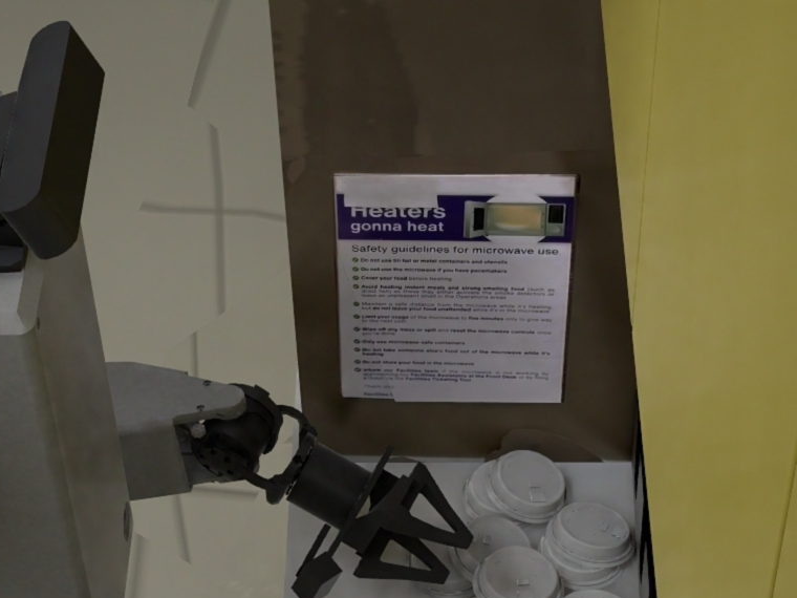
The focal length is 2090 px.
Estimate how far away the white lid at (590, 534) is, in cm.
194.4
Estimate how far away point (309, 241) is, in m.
1.865
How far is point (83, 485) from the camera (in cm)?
147.1
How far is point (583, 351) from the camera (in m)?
1.950
